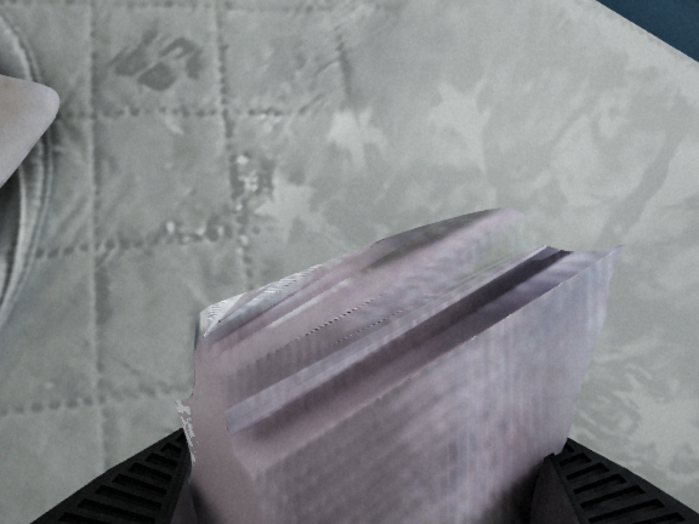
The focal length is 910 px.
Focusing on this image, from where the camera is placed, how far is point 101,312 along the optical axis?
29.5 centimetres

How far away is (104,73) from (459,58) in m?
0.146

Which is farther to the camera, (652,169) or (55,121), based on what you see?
(652,169)

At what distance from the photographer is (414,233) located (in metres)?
0.132

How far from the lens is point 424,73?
378mm

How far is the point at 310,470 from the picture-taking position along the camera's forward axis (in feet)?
0.464

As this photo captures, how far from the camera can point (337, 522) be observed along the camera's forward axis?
15.1cm

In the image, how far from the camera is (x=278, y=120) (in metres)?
0.349

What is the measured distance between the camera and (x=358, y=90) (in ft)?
1.200

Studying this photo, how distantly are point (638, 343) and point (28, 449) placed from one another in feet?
0.699

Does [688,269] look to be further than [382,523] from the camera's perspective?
Yes

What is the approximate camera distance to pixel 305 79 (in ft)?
1.189

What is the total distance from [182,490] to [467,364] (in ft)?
0.205

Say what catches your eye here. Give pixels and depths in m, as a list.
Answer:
- crumpled plastic packet [510, 326]: 0.155 m

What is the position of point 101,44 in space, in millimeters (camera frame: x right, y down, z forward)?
(-95, -84, 349)

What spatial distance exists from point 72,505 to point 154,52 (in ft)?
0.736

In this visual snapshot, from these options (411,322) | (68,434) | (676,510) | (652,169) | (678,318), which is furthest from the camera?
(652,169)

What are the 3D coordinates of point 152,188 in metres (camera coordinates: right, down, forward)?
(-0.070, -0.026, 0.322)
